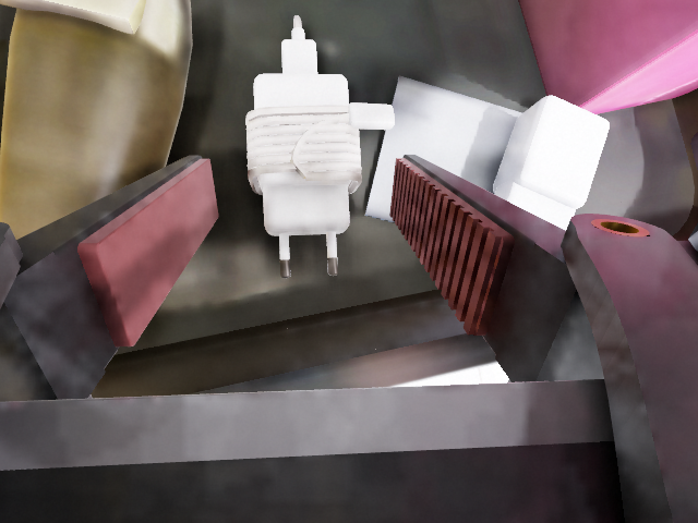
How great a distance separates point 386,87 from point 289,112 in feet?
0.201

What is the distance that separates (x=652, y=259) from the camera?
0.038m

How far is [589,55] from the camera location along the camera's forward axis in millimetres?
143

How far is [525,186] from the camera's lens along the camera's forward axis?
0.448 feet

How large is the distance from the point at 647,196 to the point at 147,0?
0.225 m

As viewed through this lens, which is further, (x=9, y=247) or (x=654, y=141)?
(x=654, y=141)

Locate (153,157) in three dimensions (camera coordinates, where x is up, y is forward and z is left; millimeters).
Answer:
(36, 108, 68)

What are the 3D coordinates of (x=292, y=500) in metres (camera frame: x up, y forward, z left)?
(-0.014, 0.018, 0.003)

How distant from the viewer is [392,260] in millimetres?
147

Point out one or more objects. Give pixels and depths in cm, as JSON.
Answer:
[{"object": "white charger", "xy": [295, 153], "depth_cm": 11.3}]

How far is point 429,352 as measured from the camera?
8.9cm

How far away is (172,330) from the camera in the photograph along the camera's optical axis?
12.9cm

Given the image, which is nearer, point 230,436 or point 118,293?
point 230,436

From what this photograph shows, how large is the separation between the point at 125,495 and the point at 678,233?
9.07 inches

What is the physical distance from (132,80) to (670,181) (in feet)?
0.778

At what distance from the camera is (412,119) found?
15.1cm

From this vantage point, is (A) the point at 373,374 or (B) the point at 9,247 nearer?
(B) the point at 9,247

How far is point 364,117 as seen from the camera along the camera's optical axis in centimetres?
11.9
